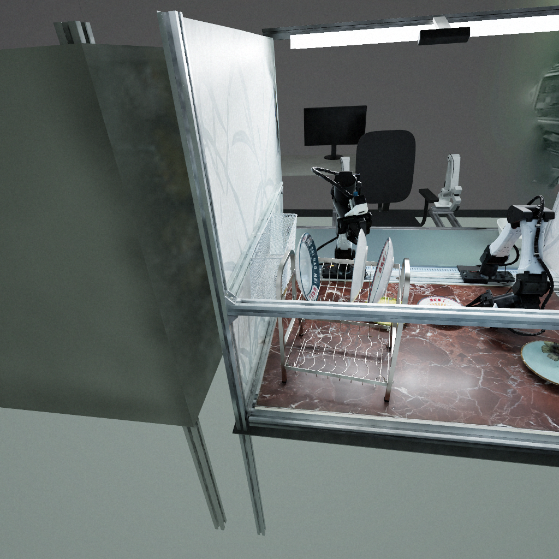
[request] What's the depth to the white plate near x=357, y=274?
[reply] ~33.8 inches
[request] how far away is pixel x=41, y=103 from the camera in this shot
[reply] ~24.3 inches
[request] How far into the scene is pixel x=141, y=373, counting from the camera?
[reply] ~38.2 inches
